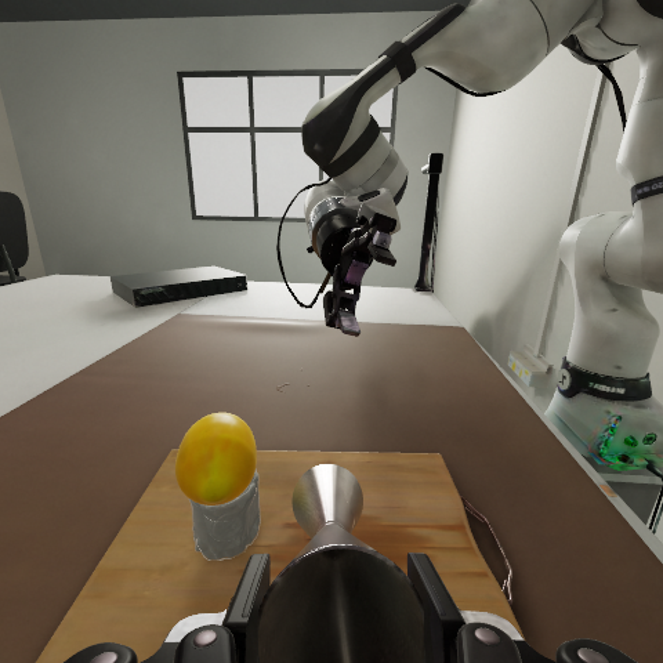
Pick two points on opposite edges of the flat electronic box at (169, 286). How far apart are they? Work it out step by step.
Real span ≈ 43.3 cm
Edges: (114, 292), (246, 279)
Span in pixels = √((246 − 114)² + (292 − 279)²) = 133 px
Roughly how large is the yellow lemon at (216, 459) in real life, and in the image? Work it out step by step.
Real span ≈ 7.3 cm
Edges: (216, 413), (216, 505)
Span in pixels = 505 − 413 = 92 px
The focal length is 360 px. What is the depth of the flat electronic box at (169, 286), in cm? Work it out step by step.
Depth = focal length × real span ÷ span in pixels = 360 × 43.3 ÷ 133 = 117.2 cm
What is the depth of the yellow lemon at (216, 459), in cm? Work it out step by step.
Depth = focal length × real span ÷ span in pixels = 360 × 7.3 ÷ 92 = 28.6 cm
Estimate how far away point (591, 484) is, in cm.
41.2
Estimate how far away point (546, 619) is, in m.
0.274
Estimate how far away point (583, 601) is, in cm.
28.7
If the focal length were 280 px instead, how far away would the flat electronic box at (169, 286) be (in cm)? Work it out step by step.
Depth = focal length × real span ÷ span in pixels = 280 × 43.3 ÷ 133 = 91.2 cm
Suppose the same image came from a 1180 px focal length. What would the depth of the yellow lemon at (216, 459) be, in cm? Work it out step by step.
Depth = focal length × real span ÷ span in pixels = 1180 × 7.3 ÷ 92 = 93.6 cm
